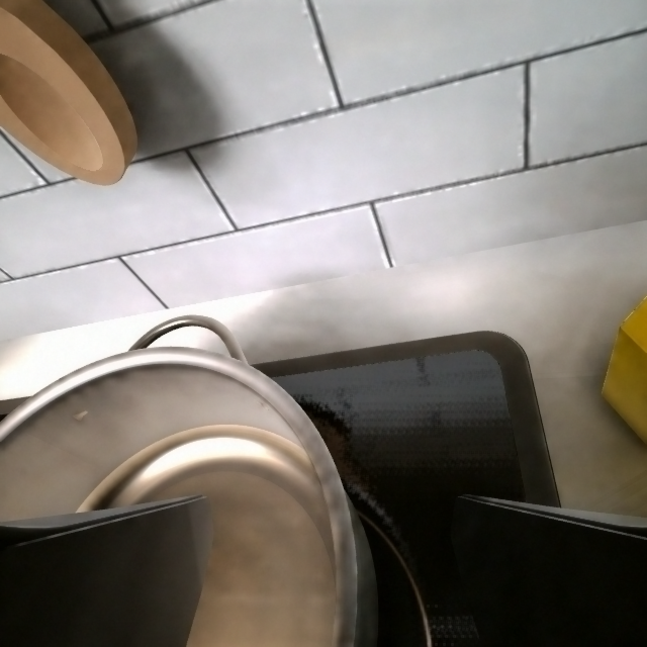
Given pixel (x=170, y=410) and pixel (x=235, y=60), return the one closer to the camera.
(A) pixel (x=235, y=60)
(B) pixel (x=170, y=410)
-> A
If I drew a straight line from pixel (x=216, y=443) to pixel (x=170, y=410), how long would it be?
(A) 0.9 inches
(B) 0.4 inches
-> A
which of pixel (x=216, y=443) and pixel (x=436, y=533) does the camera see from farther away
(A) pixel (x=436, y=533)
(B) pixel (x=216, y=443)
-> B
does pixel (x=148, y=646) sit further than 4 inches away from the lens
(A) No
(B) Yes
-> A
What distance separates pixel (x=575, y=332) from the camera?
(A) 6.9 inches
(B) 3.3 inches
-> A
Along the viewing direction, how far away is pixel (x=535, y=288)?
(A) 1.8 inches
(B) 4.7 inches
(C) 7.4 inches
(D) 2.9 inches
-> C
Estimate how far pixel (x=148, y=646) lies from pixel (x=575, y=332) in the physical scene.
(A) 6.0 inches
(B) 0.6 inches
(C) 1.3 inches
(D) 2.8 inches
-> A
